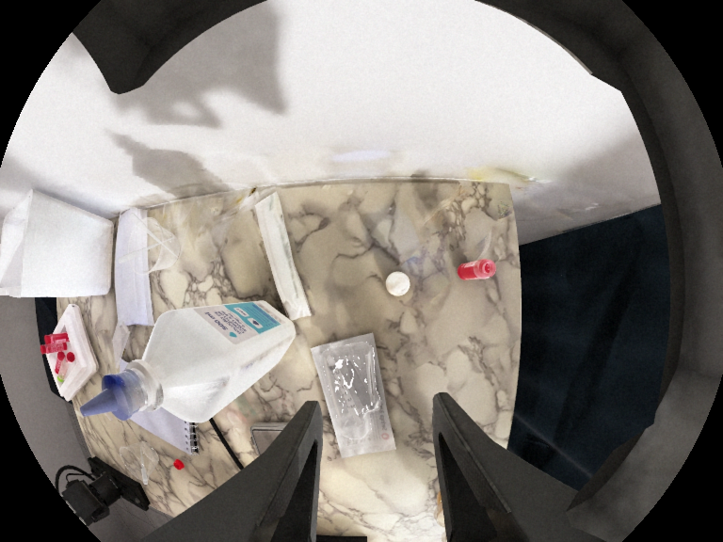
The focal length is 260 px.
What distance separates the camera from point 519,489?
34 millimetres

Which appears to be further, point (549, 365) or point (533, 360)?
point (533, 360)

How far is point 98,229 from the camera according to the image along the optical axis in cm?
24.5

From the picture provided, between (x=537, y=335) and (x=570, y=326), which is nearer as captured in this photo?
(x=570, y=326)

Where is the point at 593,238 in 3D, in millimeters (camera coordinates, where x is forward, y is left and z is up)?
(461, -580, 81)

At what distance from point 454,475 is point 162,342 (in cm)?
14.6

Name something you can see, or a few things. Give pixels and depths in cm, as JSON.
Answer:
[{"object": "open red vial", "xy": [471, 271], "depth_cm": 23.9}, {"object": "white plastic bottle", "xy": [249, 342], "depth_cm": 15.3}, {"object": "clear plastic packet", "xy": [345, 405], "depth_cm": 25.2}, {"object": "long white packet", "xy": [272, 221], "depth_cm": 27.4}, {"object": "white foam tray", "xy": [77, 333], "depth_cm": 25.2}, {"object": "white open-top container", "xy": [72, 268], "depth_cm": 19.4}]

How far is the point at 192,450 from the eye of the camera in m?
0.255

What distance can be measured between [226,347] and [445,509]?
131mm

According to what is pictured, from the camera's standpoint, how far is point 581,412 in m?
0.454

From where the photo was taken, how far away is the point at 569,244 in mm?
560

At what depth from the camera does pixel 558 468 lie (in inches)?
18.73

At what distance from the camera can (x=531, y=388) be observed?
0.723 m

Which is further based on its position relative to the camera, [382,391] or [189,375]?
[382,391]

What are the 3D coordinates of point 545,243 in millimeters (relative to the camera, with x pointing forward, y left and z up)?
(667, -576, 87)

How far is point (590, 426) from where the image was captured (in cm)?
40.6

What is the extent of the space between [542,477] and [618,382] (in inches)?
27.14

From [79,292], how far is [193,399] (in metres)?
0.330
